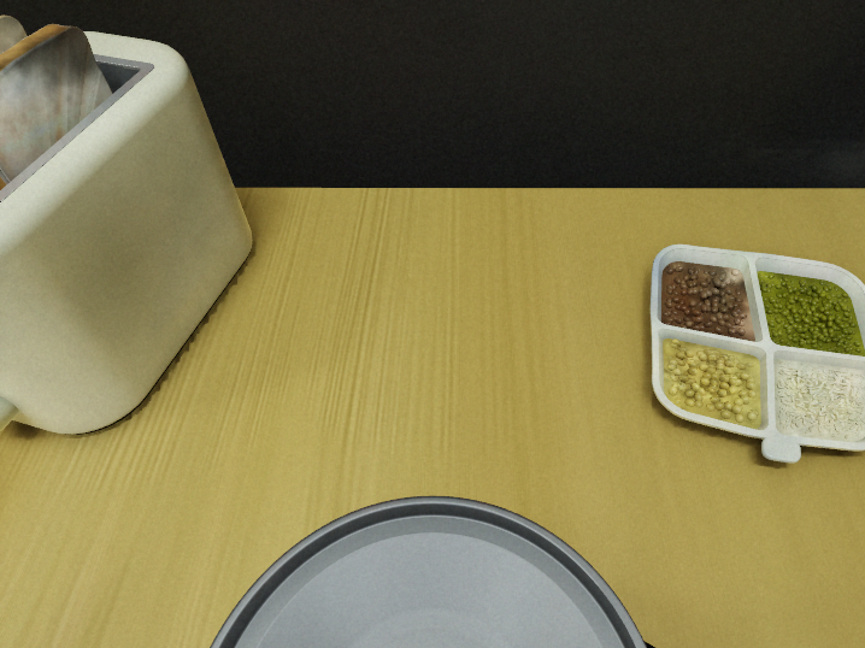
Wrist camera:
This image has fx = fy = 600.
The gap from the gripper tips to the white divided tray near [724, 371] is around 35.1 cm.
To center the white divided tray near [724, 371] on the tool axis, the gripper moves 18.9 cm to the right and 5.3 cm down.
